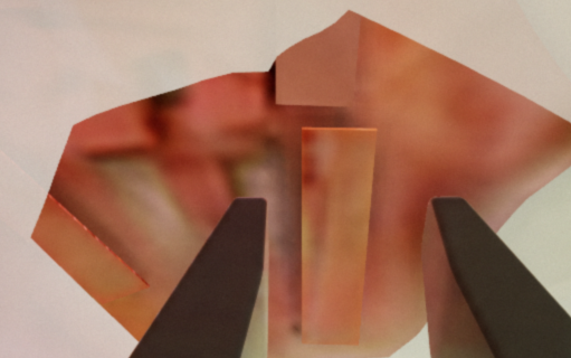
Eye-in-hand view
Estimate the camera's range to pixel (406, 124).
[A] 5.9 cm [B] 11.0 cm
B
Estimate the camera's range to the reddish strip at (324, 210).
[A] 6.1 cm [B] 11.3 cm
B
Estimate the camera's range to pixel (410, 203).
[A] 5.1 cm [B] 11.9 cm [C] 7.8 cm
B
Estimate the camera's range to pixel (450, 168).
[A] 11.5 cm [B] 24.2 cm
A
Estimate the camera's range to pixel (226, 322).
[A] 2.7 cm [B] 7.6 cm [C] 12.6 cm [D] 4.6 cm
B
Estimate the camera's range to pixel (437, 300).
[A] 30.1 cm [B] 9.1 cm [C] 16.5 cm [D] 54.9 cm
B
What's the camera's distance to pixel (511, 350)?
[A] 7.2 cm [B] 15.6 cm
A
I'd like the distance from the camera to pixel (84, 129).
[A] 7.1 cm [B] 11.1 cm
B
